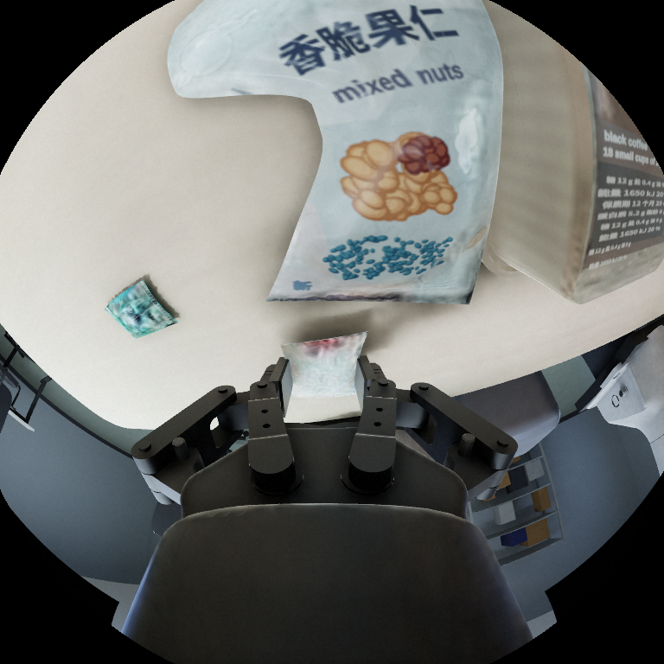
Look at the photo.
[request] Please compute the straight-line distance between the small green rectangle at (137, 312) and the small white packet at (335, 365). Tell me briefly.
[reply] Around 5.1 in, point to point.
[request] Determine whether the small white packet at (335, 365) is located at a distance greater than 3 in from the camera. Answer yes or no.
[reply] Yes.
[request] The small green rectangle at (137, 312) is how far from the camera? Tell me briefly.
[reply] I'd say 5.0 in.
[request] Depth reading at the point at (354, 227)? Tell me briefly.
[reply] Roughly 3.3 in from the viewpoint.
[request] distance from camera to the point at (207, 456)? Tell me briefly.
[reply] Maybe 3.4 in.
[request] whether the point at (520, 242) is farther from the viewer than the point at (482, 547)
Answer yes or no.
[reply] Yes.
[request] Which is the far one, the point at (521, 252) or the point at (164, 261)? Tell me briefly.
[reply] The point at (164, 261) is further.
[request] Depth to the point at (119, 386), please. Tell me briefly.
[reply] It's about 8.4 in away.
